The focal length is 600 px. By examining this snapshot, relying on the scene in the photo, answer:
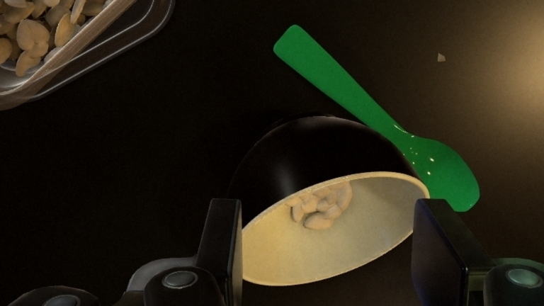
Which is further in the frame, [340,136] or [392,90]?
[392,90]

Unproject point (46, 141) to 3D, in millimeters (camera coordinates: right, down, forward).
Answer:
(-143, -7, 377)

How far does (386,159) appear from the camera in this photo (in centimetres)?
28.8

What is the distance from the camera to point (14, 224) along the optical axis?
0.385 m

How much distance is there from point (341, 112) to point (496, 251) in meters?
0.134

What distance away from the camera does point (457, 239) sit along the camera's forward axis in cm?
11.8

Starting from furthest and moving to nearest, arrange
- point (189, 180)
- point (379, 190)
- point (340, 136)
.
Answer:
point (189, 180)
point (379, 190)
point (340, 136)

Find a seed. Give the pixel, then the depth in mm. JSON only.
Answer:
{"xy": [346, 192], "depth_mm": 364}

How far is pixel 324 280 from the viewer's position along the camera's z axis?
1.267 feet

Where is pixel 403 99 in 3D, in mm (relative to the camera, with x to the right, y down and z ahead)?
(81, -33, 370)

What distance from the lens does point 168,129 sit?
0.375 metres

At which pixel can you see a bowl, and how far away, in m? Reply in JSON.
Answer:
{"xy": [268, 258], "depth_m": 0.352}

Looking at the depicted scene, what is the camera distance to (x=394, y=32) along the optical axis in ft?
1.196

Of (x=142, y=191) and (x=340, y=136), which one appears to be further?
(x=142, y=191)

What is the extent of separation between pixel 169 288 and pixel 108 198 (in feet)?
0.989

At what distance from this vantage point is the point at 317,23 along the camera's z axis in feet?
1.196

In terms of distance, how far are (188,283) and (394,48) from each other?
29.7 cm

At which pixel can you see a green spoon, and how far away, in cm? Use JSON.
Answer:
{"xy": [302, 57], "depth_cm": 36.1}

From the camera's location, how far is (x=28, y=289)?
39.1cm

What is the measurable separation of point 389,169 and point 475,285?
0.177 meters
